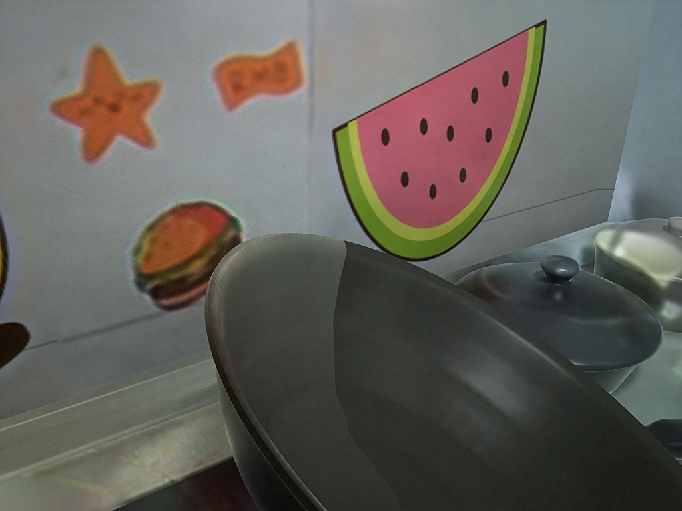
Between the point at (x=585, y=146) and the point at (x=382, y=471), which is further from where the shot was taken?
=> the point at (x=585, y=146)
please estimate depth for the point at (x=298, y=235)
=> roughly 44.7 cm
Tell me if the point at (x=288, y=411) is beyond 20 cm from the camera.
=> yes
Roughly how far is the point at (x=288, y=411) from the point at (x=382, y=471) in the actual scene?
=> roughly 7.8 cm
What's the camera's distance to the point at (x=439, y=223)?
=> roughly 74.3 cm
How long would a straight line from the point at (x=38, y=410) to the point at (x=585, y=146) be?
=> roughly 71.5 cm
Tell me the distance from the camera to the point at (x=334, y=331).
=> roughly 47.6 cm
